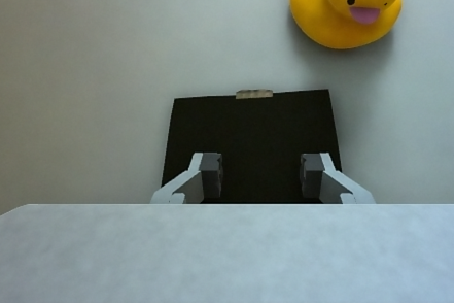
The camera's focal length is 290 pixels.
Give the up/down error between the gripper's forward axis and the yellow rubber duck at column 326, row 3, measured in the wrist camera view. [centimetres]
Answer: 7.7 cm up
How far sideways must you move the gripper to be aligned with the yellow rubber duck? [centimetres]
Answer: 3.9 cm right
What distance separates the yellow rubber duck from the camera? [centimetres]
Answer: 17.2 cm
